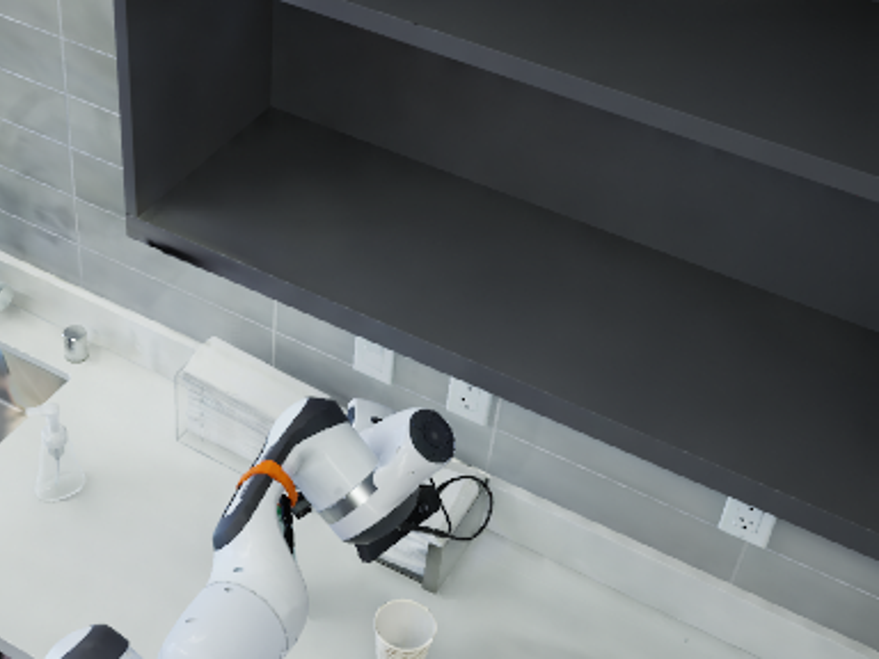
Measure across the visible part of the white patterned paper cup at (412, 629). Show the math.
Actual size: about 9.1 cm
Edges: (373, 629), (437, 629)
Size in pixels = 437 - 373 = 64 px
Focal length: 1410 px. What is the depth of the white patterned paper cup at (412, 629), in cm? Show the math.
Depth = focal length * actual size / size in pixels = 1410 * 9.1 / 64 = 200.5 cm
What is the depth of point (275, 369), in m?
2.281
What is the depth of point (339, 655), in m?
2.091
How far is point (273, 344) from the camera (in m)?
2.337
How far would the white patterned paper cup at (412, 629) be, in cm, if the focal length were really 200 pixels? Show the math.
Depth = focal length * actual size / size in pixels = 200 * 9.1 / 64 = 28.4 cm
